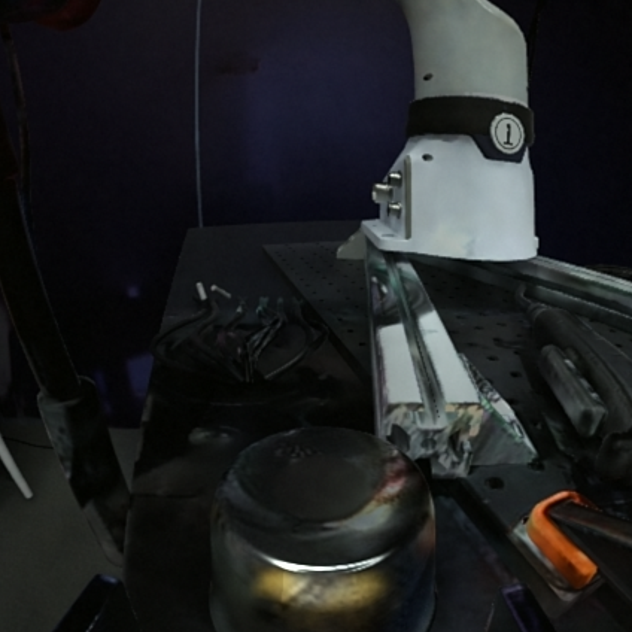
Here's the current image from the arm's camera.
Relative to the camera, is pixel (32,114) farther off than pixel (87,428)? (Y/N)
Y.
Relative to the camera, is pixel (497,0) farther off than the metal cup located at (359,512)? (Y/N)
Y.
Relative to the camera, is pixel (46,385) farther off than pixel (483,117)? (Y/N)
N.
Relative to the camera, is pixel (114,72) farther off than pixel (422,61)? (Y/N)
Y.
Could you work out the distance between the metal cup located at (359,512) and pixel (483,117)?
0.315 m.
